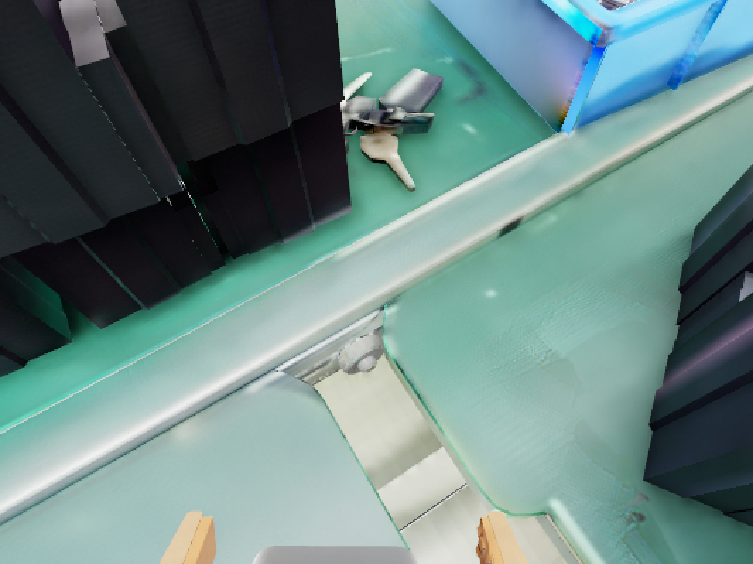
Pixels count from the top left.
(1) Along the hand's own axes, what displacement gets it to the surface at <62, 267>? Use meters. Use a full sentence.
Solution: Along the gripper's own axes, the surface at <62, 267> is offset from the fingertips by 0.163 meters to the left, 0.032 meters up and 0.166 meters forward.
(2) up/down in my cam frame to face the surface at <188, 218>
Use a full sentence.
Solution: To point straight at the surface at <188, 218>, the robot's hand shifts in its camera picture up.
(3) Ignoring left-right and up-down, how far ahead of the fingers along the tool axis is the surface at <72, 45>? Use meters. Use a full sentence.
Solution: The fingertips would draw even with the surface at <72, 45> after a forward move of 0.082 meters.
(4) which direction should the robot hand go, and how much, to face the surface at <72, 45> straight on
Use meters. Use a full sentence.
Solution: To point right at the surface at <72, 45>, I need to shift 0.098 meters to the left and 0.136 meters up.
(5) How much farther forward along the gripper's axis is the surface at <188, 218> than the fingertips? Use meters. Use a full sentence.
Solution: The axial distance from the jaws to the surface at <188, 218> is 0.197 meters.
